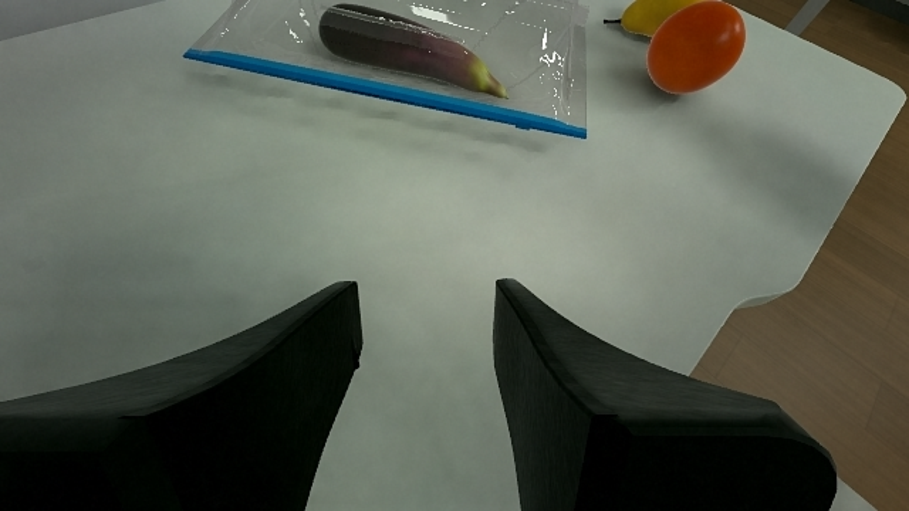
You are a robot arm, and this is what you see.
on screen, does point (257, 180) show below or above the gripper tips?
above
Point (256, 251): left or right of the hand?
left
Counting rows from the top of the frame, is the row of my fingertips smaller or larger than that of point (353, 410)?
smaller
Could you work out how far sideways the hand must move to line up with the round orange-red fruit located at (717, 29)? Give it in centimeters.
23.2 centimeters right
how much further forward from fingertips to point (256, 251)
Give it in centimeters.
about 12.7 centimeters
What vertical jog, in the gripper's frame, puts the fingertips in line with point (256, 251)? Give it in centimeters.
3.2 centimeters down
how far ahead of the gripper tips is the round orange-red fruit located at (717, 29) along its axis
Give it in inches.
about 10.4 inches
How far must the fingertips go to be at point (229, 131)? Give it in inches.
about 10.8 inches
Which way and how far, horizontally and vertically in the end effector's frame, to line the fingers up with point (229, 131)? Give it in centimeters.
17.1 centimeters left / 3.8 centimeters up
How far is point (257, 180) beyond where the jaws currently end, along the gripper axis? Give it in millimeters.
about 173 millimeters
